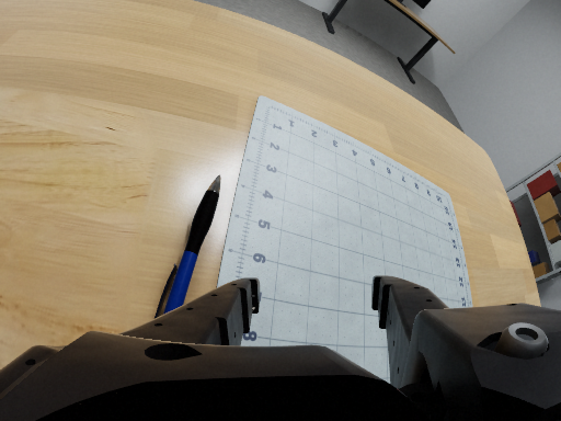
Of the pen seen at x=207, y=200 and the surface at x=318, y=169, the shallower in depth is the pen seen at x=207, y=200.
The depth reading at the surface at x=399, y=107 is 41.9cm.
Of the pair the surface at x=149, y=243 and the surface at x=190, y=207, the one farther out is the surface at x=190, y=207.
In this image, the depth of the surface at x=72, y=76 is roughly 17.3cm.
